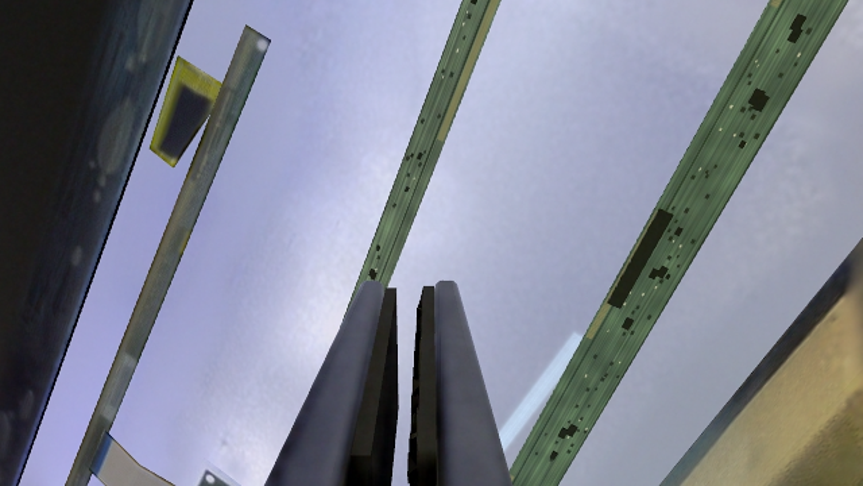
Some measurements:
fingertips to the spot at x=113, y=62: 8 inches.
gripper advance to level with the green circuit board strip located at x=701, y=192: 4 inches.
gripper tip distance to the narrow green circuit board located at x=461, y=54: 5 inches.
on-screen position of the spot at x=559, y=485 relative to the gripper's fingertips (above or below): Below.
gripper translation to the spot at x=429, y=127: 0 inches to the right, then 1 inch up, then 5 inches forward.
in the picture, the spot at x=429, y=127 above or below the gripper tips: Above.
